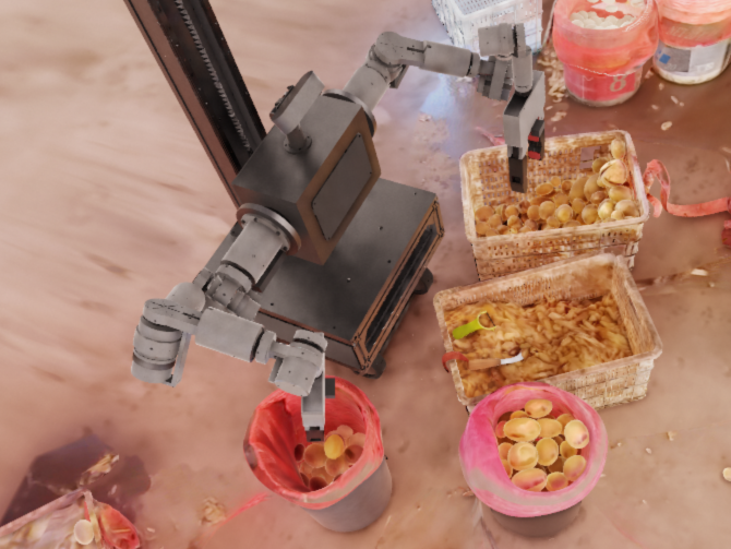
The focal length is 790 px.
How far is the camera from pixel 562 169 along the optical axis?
2505 mm

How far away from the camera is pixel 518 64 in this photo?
6.215 feet

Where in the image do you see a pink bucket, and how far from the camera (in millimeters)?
(702, 24), 2592 millimeters

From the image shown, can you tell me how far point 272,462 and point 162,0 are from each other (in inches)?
41.61

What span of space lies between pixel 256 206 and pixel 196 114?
26.1cm

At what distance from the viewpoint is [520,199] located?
2612mm

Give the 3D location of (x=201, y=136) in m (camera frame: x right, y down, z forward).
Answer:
(-0.405, -0.338, 1.988)

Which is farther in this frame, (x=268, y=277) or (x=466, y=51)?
(x=466, y=51)

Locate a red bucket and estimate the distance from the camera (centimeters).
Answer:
[607, 63], 266.5 centimeters

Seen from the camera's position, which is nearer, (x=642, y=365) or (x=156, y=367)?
(x=156, y=367)

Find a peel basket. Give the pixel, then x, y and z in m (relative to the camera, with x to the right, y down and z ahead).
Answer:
(603, 275), at (0.687, 0.003, 2.240)

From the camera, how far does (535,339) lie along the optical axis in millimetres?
2191

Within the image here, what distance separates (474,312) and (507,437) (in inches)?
17.71

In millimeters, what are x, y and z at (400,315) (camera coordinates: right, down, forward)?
(113, 132, 2479)

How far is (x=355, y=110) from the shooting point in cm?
189.4

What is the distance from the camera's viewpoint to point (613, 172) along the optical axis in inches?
90.53

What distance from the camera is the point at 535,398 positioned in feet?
6.206

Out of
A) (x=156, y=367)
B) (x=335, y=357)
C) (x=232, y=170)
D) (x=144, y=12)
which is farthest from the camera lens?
(x=335, y=357)

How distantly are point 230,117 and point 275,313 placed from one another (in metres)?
0.519

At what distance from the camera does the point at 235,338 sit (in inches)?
55.49
